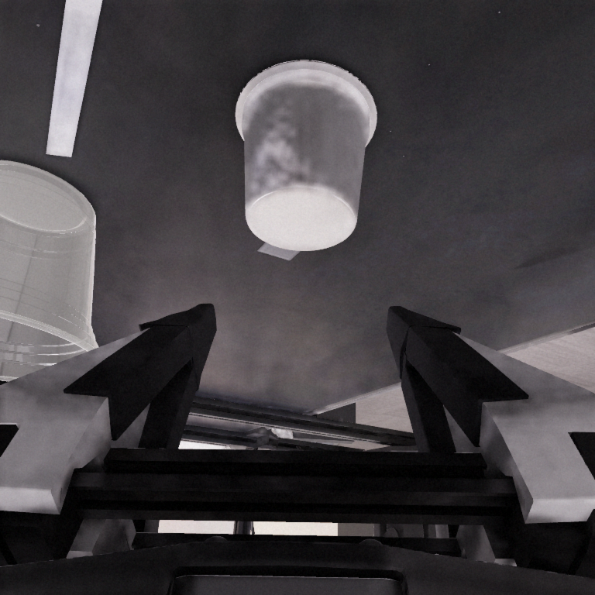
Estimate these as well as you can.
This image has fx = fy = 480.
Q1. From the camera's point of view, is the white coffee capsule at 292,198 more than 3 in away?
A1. Yes

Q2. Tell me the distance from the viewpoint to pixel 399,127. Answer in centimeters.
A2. 17.1 cm.

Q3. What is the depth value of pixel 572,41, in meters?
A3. Approximately 0.139 m.

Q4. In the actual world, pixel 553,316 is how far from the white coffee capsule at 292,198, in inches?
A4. About 9.4 in.

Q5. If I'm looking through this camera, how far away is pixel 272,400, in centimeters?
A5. Somewhere near 54.6 cm.

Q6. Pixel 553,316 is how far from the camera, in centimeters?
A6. Somewhere near 30.8 cm.

